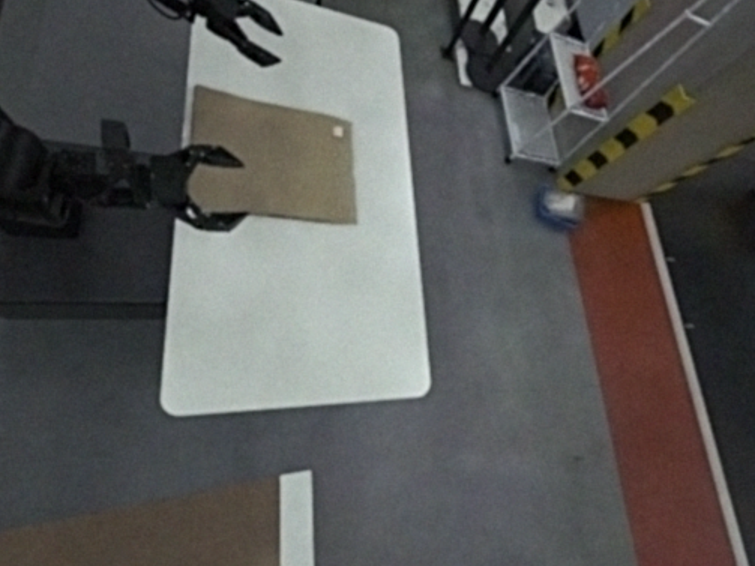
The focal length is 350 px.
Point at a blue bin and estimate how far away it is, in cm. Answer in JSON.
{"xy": [562, 215], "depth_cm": 225.9}
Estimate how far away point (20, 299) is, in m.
1.052
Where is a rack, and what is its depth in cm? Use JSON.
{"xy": [521, 126], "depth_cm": 234.6}
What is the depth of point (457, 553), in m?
1.606
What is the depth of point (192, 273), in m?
0.784
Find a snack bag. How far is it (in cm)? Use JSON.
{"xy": [583, 66], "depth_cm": 196.7}
